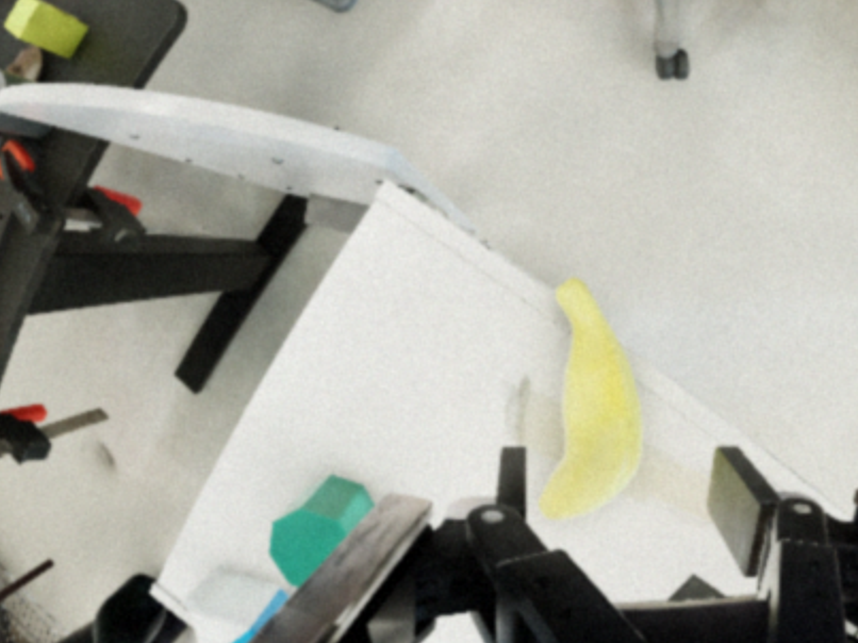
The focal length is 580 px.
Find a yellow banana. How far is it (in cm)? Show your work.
Pixel: (614, 446)
Endpoints: (587, 512), (603, 315)
Size in pixels = √((603 − 587)² + (512 − 315)²) = 198 px
True size ≈ 7.7 cm
Distance = focal length × true size ÷ size in pixels = 580 × 7.7 ÷ 198 = 22.6 cm
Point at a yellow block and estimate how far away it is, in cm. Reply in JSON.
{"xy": [33, 11], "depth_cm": 27.6}
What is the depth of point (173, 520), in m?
1.16
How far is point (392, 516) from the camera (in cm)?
10.9
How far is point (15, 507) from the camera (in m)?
1.19
